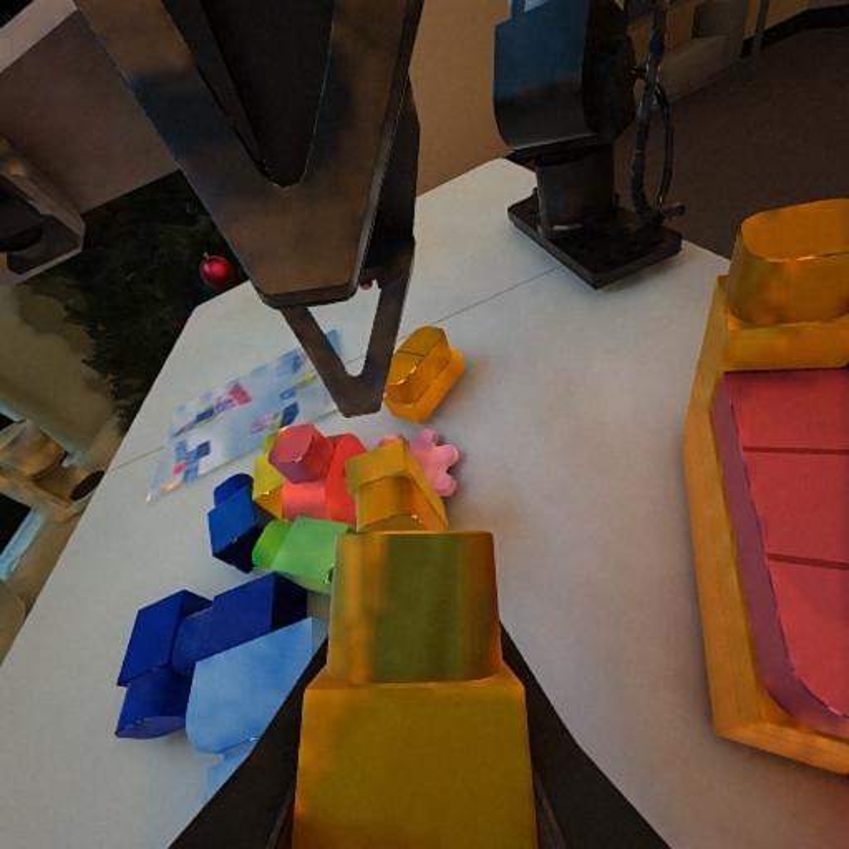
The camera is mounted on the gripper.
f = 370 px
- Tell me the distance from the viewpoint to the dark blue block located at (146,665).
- It's about 185 millimeters away.
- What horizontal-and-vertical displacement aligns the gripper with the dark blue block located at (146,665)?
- Translate 135 millimeters to the left and 101 millimeters down.
